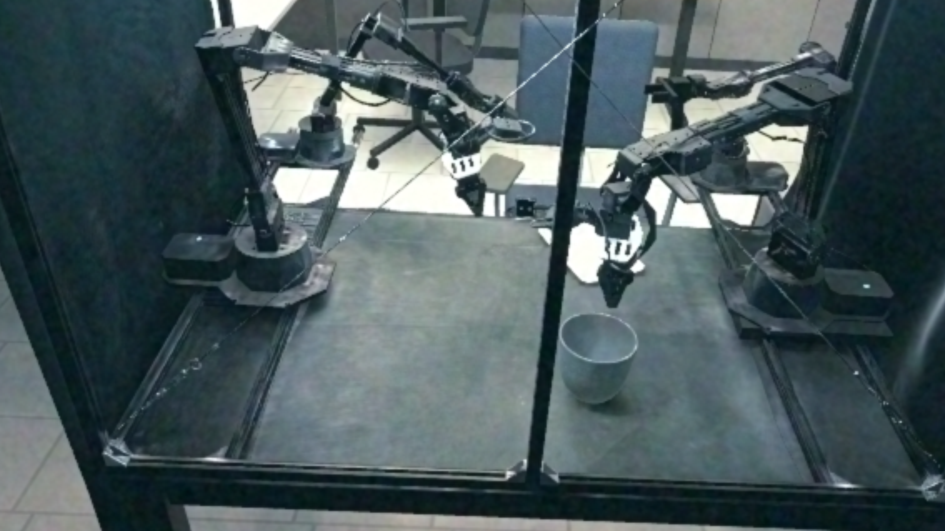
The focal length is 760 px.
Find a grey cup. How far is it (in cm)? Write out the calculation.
Location: (602, 340)
Endpoints: (598, 313), (598, 402)
Size in pixels = 402 − 313 = 89 px
True size ≈ 14.6 cm
Distance = focal length × true size / size in pixels = 760 × 14.6 / 89 = 124.7 cm
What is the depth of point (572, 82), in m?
0.74
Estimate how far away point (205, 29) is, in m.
1.47
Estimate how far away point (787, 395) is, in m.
1.24
